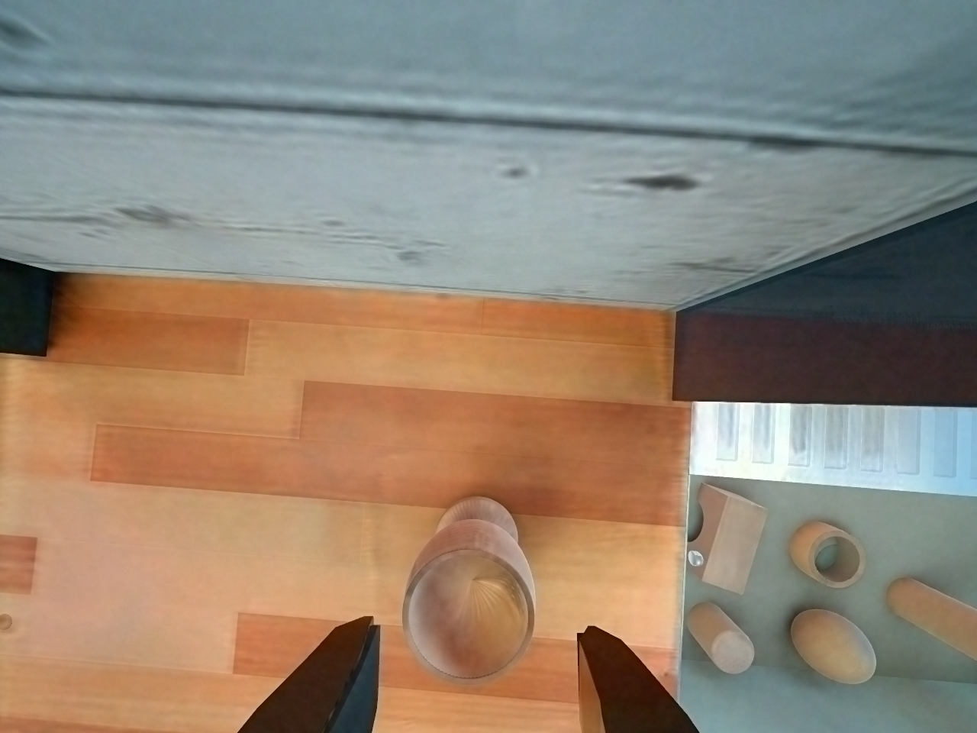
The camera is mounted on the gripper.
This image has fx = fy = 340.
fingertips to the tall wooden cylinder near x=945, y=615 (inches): 13
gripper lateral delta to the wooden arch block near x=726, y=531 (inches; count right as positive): 6
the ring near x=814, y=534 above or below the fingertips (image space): above
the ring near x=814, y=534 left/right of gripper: right
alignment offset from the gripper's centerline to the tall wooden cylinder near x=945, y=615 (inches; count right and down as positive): 12, 3
